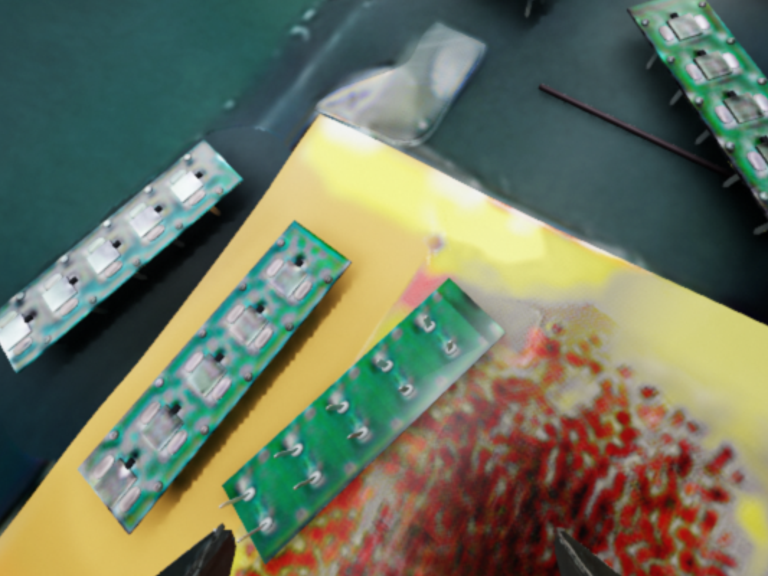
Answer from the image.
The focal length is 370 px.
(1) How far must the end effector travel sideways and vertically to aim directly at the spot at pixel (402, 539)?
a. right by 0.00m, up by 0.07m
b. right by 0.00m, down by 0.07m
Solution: b
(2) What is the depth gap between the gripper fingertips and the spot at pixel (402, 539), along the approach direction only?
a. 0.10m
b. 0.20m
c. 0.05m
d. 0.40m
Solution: c
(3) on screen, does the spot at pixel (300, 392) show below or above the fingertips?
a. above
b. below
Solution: a
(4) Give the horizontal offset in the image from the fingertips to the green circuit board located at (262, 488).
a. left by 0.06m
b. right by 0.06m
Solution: a
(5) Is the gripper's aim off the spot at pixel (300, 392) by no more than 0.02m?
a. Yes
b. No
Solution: b
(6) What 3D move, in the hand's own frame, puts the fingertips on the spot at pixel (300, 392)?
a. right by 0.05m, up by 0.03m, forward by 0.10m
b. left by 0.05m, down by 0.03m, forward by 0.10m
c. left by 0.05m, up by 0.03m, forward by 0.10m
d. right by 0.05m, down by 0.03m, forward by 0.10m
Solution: b
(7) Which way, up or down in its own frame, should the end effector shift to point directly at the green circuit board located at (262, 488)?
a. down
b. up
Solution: a
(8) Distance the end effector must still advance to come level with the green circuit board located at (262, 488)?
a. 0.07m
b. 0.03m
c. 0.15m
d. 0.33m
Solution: a
